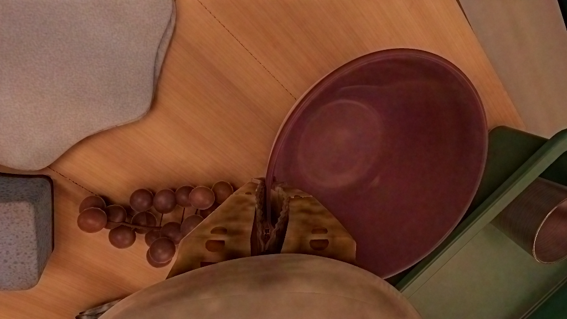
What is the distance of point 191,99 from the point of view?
0.250 metres

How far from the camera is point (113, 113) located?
8.99 inches

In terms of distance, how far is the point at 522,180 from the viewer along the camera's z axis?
275mm

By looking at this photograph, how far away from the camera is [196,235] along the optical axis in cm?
13.8

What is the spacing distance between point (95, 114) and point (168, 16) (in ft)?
0.257

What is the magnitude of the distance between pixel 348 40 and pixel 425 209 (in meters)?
0.142

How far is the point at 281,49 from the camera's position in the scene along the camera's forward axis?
256 mm

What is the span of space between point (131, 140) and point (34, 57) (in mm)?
74

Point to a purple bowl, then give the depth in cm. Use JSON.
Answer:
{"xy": [393, 170], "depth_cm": 28.6}

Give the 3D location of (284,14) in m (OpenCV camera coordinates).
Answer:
(0.001, -0.102, 0.247)

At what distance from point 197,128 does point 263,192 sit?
9.9 cm

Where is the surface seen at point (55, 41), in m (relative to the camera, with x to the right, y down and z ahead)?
(-0.136, -0.070, 0.208)

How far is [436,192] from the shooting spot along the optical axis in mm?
264

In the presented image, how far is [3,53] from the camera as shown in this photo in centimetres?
20.3

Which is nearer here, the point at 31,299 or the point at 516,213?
the point at 31,299

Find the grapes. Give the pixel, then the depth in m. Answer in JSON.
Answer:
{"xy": [168, 236], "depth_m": 0.242}

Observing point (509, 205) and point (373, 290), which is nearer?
point (373, 290)

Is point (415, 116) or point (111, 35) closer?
point (111, 35)

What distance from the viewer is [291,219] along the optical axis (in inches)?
6.05
